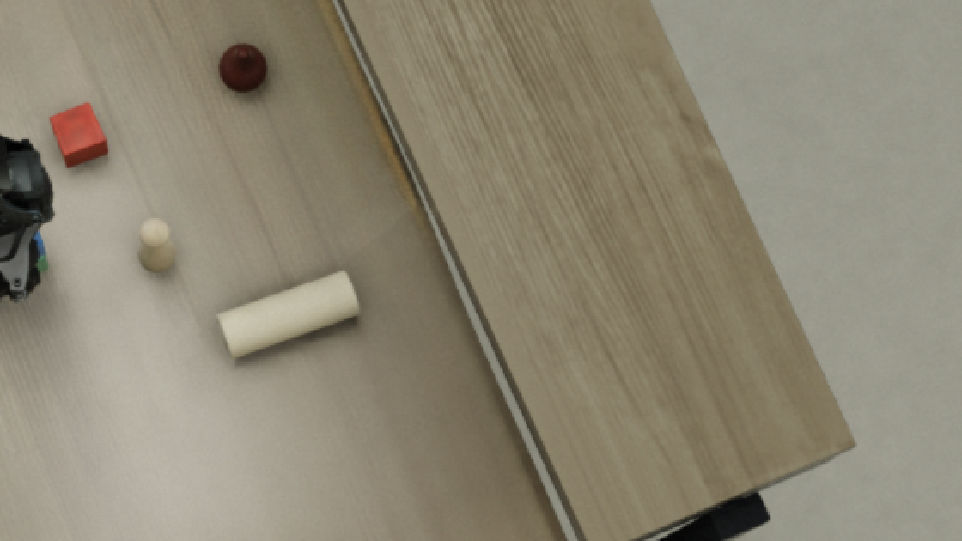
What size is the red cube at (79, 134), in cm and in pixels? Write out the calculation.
True size ≈ 3.1 cm
Edge pixels: (56, 143), (100, 127)
Apparent size = √((100 − 56)² + (143 − 127)²) = 47 px
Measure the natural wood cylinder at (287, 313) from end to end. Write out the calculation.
True size ≈ 9.1 cm
Edge pixels: (221, 337), (353, 291)
Apparent size = √((353 − 221)² + (337 − 291)²) = 140 px
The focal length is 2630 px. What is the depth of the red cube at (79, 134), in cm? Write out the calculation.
Depth = focal length × true size ÷ apparent size = 2630 × 3.1 ÷ 47 = 173.5 cm
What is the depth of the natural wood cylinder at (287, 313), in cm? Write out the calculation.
Depth = focal length × true size ÷ apparent size = 2630 × 9.1 ÷ 140 = 170.9 cm
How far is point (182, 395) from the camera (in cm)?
172.9
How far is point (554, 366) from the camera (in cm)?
161.3
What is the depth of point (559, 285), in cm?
162.3
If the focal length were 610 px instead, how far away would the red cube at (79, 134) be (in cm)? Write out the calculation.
Depth = focal length × true size ÷ apparent size = 610 × 3.1 ÷ 47 = 40.2 cm
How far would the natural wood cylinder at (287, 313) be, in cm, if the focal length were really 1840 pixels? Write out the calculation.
Depth = focal length × true size ÷ apparent size = 1840 × 9.1 ÷ 140 = 119.6 cm
